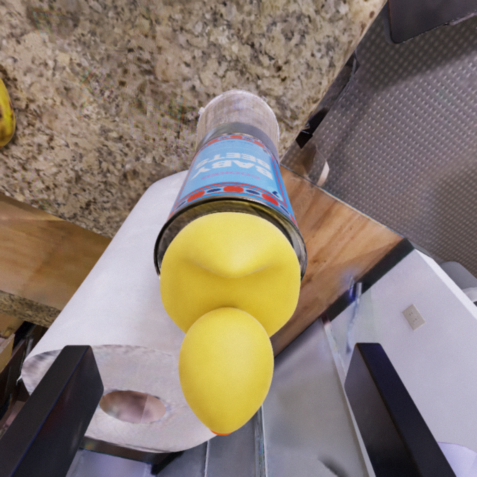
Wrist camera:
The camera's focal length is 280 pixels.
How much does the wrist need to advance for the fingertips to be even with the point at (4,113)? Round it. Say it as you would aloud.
Twenty-nine centimetres
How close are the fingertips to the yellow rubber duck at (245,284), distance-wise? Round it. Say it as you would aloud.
Two centimetres
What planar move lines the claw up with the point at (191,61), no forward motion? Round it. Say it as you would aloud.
Five centimetres to the left and twelve centimetres up
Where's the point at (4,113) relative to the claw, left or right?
Left
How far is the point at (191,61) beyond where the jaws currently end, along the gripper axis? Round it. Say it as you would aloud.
Thirty centimetres
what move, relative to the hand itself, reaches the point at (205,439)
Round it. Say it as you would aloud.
Two centimetres to the left, seventeen centimetres down and six centimetres forward
